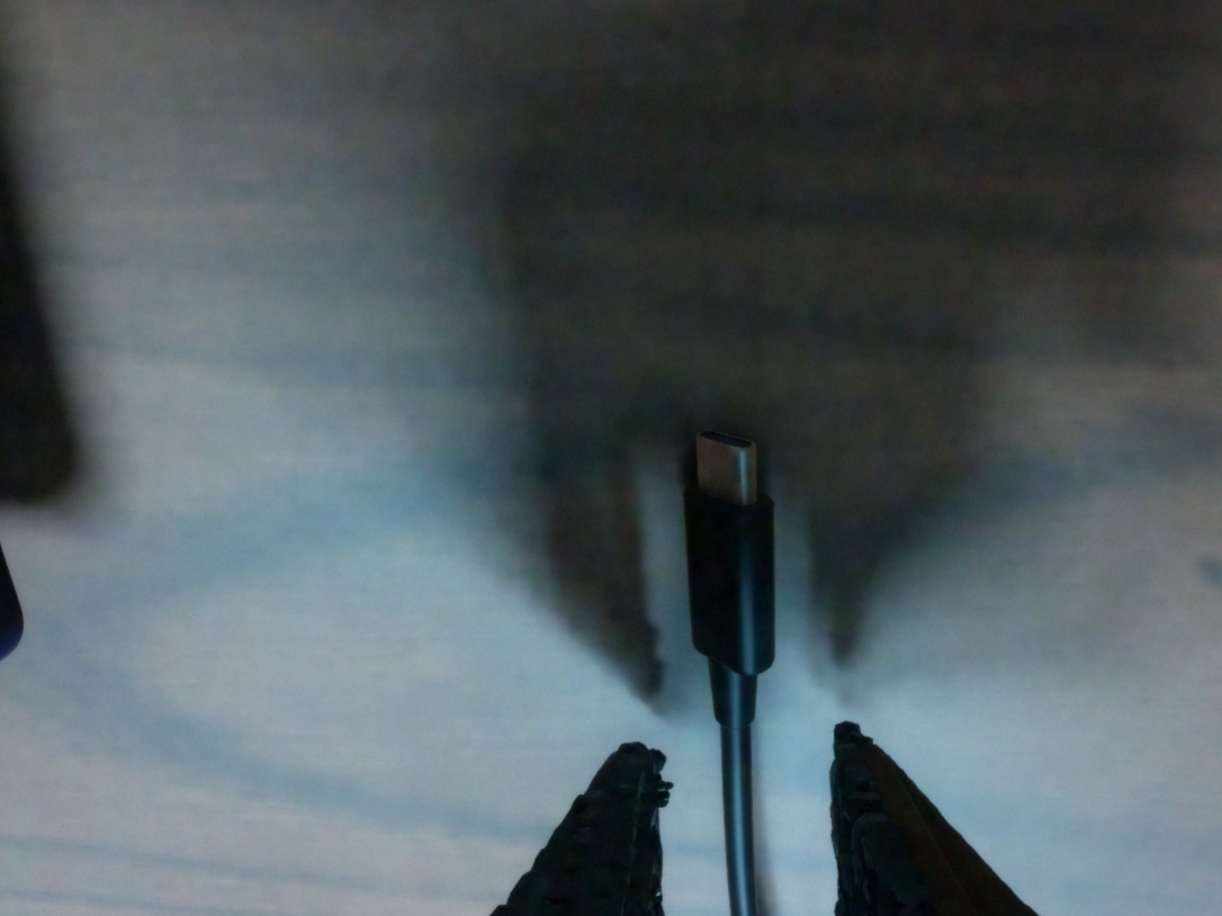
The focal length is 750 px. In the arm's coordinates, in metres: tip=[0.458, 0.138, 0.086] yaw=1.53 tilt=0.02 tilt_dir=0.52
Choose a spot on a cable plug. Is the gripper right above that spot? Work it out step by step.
Cable plug: at (715, 586)
Going straight down, the gripper lands at: (740, 749)
Error right in the image ≈ -0.002 m
Error up in the image ≈ 0.025 m
Image right, in the arm's axes = (cos(yaw), sin(yaw)) = (cos(1.53), sin(1.53)) = (0.041, 0.999)
Image up, in the arm's axes = (-sin(yaw), cos(yaw)) = (-0.999, 0.041)
Move = error right * image right + error up * image up = -0.002 * (0.041, 0.999) + 0.025 * (-0.999, 0.041) = (-0.025, -0.001) m
Goal = tip + move = (0.458, 0.138) + (-0.025, -0.001) = (0.433, 0.137) m
Distance to move = sqrt((-0.025)^2 + (-0.001)^2) = 0.025 m
Lined up (within 0.02 m)? 0.025 >= 0.02, so no
